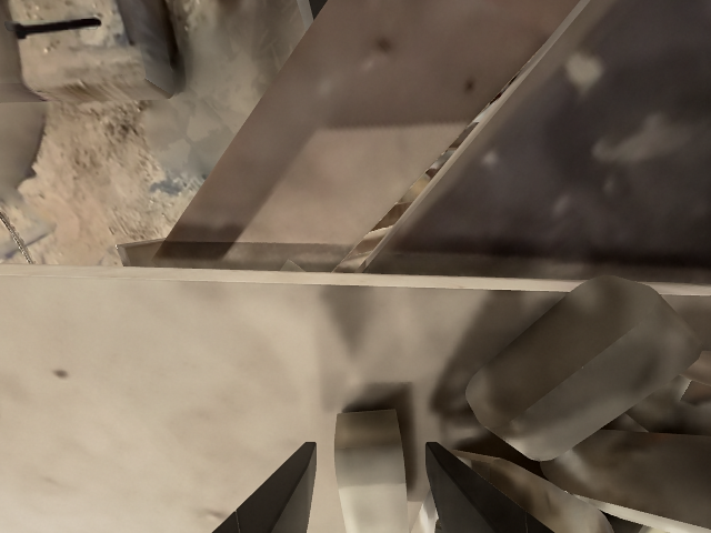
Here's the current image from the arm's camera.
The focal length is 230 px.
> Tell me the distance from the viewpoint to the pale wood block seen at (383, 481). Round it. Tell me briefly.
About 8cm from the camera.
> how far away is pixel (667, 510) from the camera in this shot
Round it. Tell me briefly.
Roughly 6cm from the viewpoint.
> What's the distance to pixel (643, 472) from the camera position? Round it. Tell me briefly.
7cm from the camera.
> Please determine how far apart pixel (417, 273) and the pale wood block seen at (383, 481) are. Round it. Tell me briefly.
Approximately 7cm.
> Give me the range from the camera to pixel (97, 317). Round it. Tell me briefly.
8cm, roughly.
